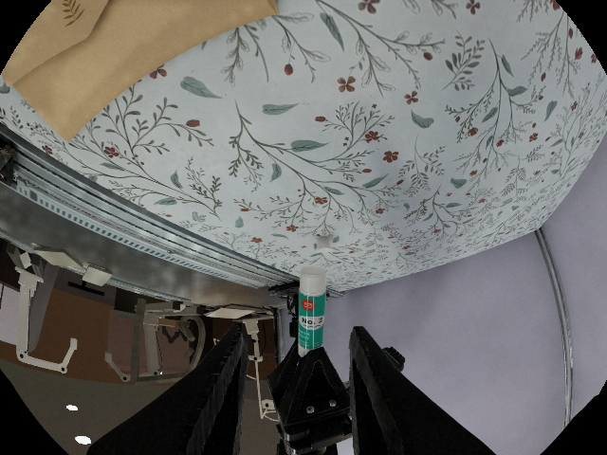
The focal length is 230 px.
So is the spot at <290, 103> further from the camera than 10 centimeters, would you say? yes
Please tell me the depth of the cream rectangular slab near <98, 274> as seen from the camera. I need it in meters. around 0.442 meters
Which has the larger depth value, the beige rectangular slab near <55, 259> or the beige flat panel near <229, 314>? the beige flat panel
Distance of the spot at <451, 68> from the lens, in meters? around 0.122 meters
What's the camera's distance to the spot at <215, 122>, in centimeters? around 16.1 centimeters
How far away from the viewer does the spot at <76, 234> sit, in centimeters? around 27.9 centimeters
